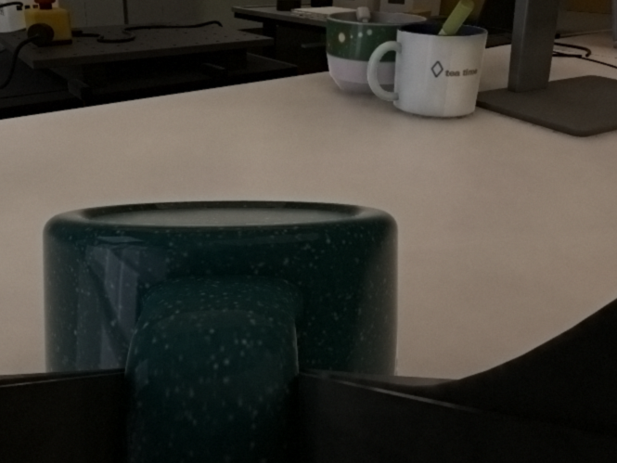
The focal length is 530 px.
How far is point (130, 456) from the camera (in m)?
0.07
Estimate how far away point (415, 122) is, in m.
0.60
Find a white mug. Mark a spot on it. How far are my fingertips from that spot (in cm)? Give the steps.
Where the fingertips would meet: pixel (212, 392), depth: about 9.2 cm
White mug: pixel (451, 79), depth: about 58.6 cm
Ahead = object depth - fingertip depth = 58.6 - 9.2 = 49.4 cm
Right of the fingertips: about 23.4 cm
Down from the fingertips: about -13.8 cm
Total distance = sqrt(ahead^2 + right^2 + down^2) = sqrt(49.4^2 + 23.4^2 + (-13.8)^2) = 56.4 cm
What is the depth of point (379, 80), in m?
0.69
